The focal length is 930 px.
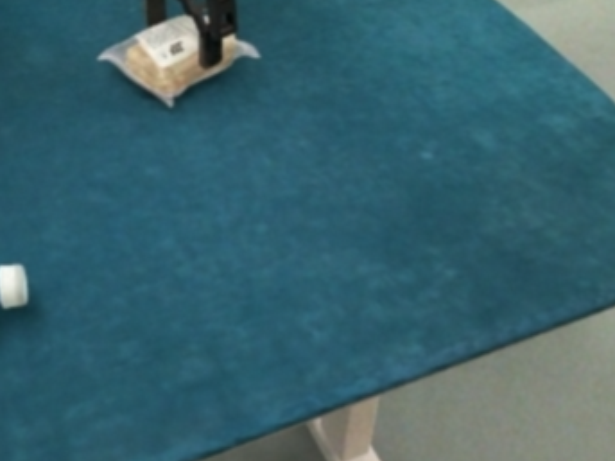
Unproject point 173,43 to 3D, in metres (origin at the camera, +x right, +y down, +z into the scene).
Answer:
(-0.132, -0.183, 0.919)

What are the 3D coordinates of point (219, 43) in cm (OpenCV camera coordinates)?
(-8.4, -17.9, 90.0)

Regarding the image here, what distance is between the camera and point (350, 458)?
1461 mm

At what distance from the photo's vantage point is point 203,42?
2.933ft

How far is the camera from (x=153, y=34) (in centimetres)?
92.9

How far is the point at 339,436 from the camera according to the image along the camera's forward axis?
1.434 metres

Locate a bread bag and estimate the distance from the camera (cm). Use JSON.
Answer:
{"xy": [142, 56], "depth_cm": 91.1}

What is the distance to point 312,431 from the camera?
59.83 inches

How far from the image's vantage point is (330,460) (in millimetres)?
1474

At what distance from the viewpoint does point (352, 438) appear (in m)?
1.421

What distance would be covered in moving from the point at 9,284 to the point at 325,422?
870 millimetres

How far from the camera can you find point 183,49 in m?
0.916
